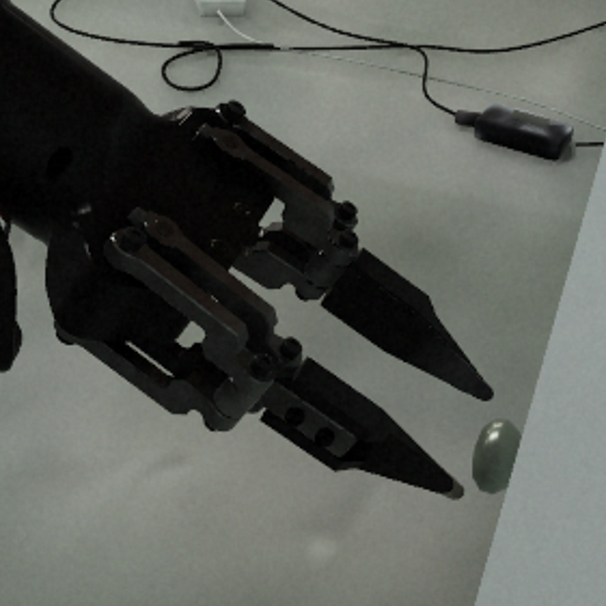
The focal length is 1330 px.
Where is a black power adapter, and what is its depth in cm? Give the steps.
Location: (494, 126)
Endpoints: (456, 112), (568, 144)
Span in the image = √((568 - 456)² + (144 - 112)²) = 116 px
Actual span ≈ 17.4 cm
Distance from the camera = focal length × actual span / span in the image = 1330 × 17.4 / 116 = 199.5 cm
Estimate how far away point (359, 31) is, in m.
2.156
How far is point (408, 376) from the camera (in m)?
1.459
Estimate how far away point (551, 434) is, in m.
0.204
